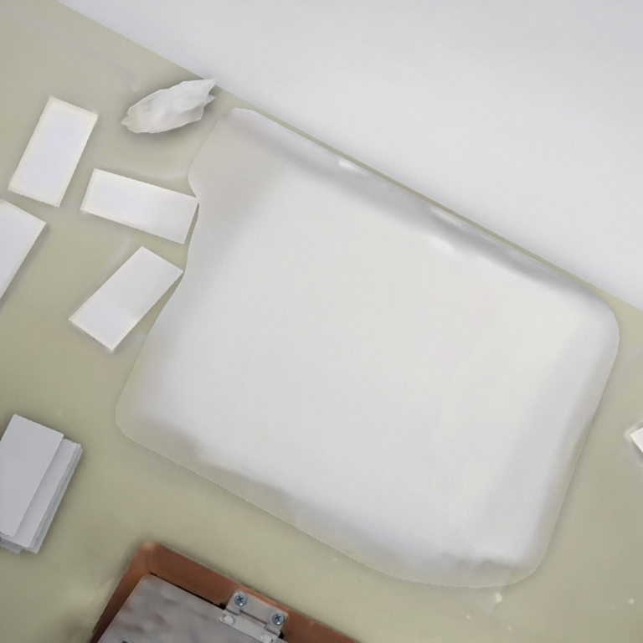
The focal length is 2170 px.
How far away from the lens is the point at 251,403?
1.38 metres

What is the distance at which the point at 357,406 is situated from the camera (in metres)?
1.39

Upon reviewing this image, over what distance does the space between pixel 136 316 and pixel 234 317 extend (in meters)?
0.06

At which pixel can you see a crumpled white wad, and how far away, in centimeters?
[152, 115], 145.9 centimeters

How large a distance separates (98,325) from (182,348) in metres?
0.06

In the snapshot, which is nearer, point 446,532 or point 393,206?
point 446,532

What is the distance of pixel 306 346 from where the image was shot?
4.602ft

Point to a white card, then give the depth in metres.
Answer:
(48,523), 1.333 metres

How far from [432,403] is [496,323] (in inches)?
2.94

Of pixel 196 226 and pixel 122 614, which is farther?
pixel 196 226

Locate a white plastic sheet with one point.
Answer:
(413, 416)

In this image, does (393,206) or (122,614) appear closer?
(122,614)

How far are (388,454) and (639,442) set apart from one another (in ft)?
0.55

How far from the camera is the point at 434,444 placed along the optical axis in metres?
1.38

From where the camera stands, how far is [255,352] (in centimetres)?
139.7

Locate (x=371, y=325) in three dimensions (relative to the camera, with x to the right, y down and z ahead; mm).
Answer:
(32, 2, 1414)

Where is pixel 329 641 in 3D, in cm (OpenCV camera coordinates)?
(0.5, 19.4, 131.3)

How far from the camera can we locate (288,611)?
1.32 m

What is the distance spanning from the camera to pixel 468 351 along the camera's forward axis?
1415mm

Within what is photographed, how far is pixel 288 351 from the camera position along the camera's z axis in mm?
1400
